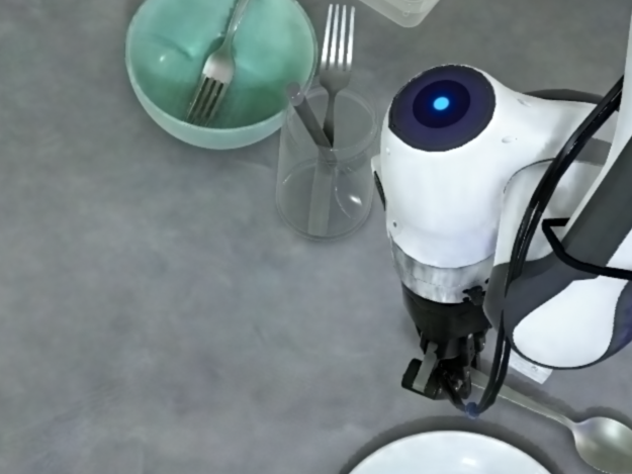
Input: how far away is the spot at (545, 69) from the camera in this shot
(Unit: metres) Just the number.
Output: 2.12
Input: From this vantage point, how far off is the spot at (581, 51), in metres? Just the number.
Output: 2.13
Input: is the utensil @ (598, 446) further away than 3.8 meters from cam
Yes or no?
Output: no
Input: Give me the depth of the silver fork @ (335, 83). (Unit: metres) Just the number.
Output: 1.94
